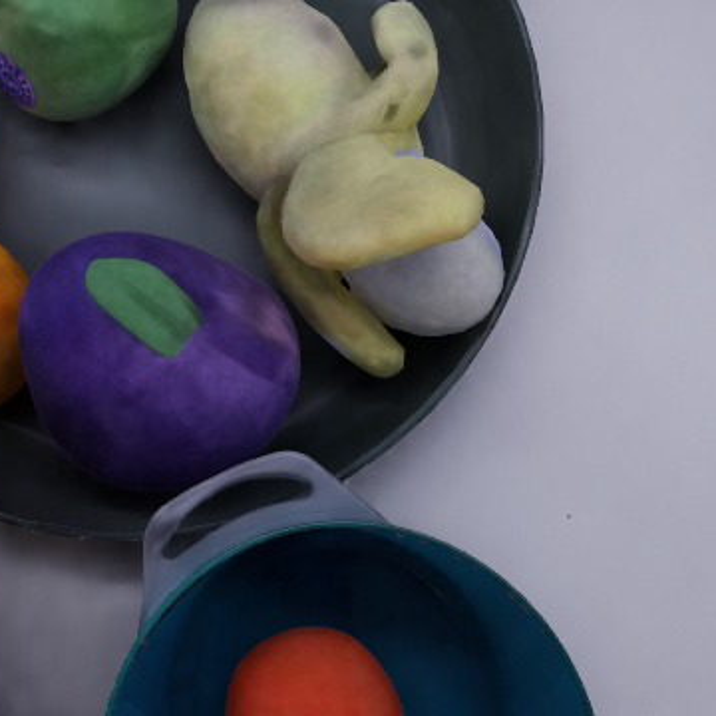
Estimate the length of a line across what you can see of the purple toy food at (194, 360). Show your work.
Physical size ≈ 7.4 cm
Opposite edges: (21, 360), (299, 360)
Size in pixels = 299 - 21 = 278 px
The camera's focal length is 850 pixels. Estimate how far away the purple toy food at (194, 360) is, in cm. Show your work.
Depth = focal length * physical size / size in pixels = 850 * 7.4 / 278 = 22.6 cm
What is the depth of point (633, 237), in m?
0.289
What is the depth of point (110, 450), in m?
0.227
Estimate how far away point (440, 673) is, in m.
0.267
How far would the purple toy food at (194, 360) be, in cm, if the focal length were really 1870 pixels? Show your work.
Depth = focal length * physical size / size in pixels = 1870 * 7.4 / 278 = 49.8 cm
